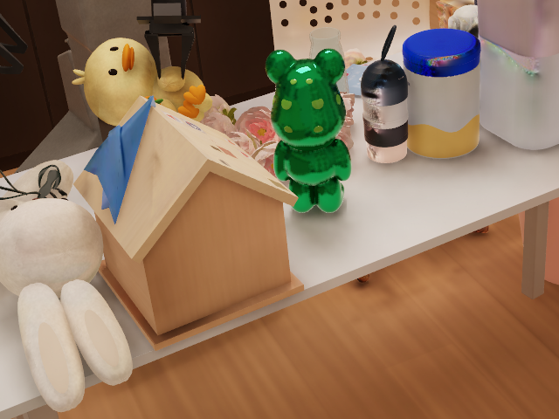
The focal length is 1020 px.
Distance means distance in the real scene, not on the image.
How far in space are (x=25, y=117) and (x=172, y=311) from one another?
6.590 feet

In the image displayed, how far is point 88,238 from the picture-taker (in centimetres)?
143.2

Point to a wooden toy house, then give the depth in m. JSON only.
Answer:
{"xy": [182, 209], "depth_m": 1.306}

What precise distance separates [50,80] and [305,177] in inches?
72.91

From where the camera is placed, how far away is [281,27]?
9.200ft

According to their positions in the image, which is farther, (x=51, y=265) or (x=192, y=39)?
(x=192, y=39)

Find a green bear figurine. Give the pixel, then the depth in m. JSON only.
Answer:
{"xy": [317, 177], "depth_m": 1.542}

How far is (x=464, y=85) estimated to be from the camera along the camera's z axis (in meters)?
1.661

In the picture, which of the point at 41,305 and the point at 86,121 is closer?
the point at 41,305

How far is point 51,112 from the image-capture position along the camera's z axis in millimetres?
3249

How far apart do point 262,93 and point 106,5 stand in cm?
152.8

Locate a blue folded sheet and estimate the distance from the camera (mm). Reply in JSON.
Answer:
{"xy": [104, 161], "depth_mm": 1356}

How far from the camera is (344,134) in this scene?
172.9cm

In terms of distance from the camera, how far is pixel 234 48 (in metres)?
3.403

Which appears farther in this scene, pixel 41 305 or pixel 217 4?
pixel 217 4

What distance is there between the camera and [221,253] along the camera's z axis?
136.8cm

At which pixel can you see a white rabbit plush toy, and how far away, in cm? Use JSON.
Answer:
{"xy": [28, 225], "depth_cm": 140.0}

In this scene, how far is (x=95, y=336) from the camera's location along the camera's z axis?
1317mm

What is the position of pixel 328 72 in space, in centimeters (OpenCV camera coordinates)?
(7.1, -19.8, 147.7)

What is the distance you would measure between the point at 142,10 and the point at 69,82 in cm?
42.0

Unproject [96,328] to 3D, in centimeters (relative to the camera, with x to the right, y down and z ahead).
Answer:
(-23.7, 15.4, 132.5)
